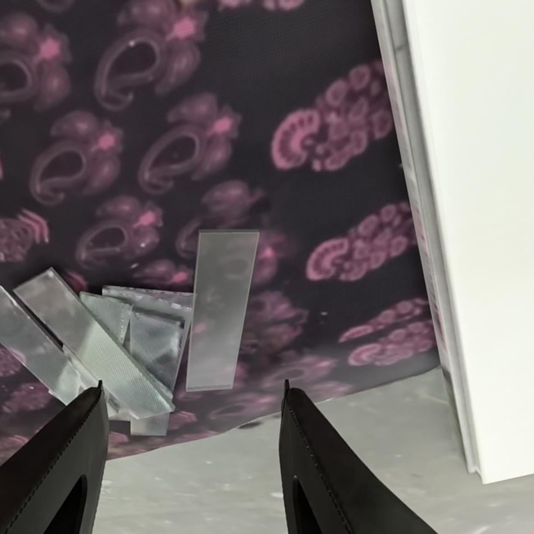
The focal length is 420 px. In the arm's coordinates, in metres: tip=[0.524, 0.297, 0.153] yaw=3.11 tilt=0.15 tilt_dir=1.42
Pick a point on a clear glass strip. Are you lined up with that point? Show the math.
Clear glass strip: pixel (218, 323)
Where the gripper would land: (203, 205)
Error right in the picture ≈ 0.008 m
Error up in the picture ≈ -0.062 m
Picture right, in the arm's axes = (cos(yaw), sin(yaw)) = (cos(3.11), sin(3.11)) = (-1.000, 0.032)
Picture up, in the arm's axes = (-sin(yaw), cos(yaw)) = (-0.032, -1.000)
Move = error right * picture right + error up * picture up = 0.008 * (-1.000, 0.032) + (-0.062) * (-0.032, -1.000) = (-0.006, 0.062) m
Goal = tip + move = (0.524, 0.297) + (-0.006, 0.062) = (0.518, 0.359) m
Length of the move = sqrt((-0.006)^2 + 0.062^2) = 0.062 m
Lined up (within 0.02 m)? 0.062 >= 0.02, so no
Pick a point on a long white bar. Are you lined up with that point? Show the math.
Long white bar: pixel (478, 163)
Where the gripper would land: (203, 205)
Error right in the picture ≈ 0.099 m
Error up in the picture ≈ 0.027 m
Picture right, in the arm's axes = (cos(yaw), sin(yaw)) = (cos(3.11), sin(3.11)) = (-1.000, 0.032)
Picture up, in the arm's axes = (-sin(yaw), cos(yaw)) = (-0.032, -1.000)
Move = error right * picture right + error up * picture up = 0.099 * (-1.000, 0.032) + 0.027 * (-0.032, -1.000) = (-0.100, -0.024) m
Goal = tip + move = (0.524, 0.297) + (-0.100, -0.024) = (0.424, 0.273) m
Length of the move = sqrt((-0.100)^2 + (-0.024)^2) = 0.103 m
Lined up (within 0.02 m)? 0.103 >= 0.02, so no
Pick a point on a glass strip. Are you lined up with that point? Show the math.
Glass strip: pixel (111, 315)
Where the gripper would land: (203, 205)
Error right in the picture ≈ -0.045 m
Error up in the picture ≈ -0.054 m
Picture right, in the arm's axes = (cos(yaw), sin(yaw)) = (cos(3.11), sin(3.11)) = (-1.000, 0.032)
Picture up, in the arm's axes = (-sin(yaw), cos(yaw)) = (-0.032, -1.000)
Move = error right * picture right + error up * picture up = -0.045 * (-1.000, 0.032) + (-0.054) * (-0.032, -1.000) = (0.047, 0.053) m
Goal = tip + move = (0.524, 0.297) + (0.047, 0.053) = (0.571, 0.350) m
Length of the move = sqrt(0.047^2 + 0.053^2) = 0.071 m
Lined up (within 0.02 m)? 0.071 >= 0.02, so no
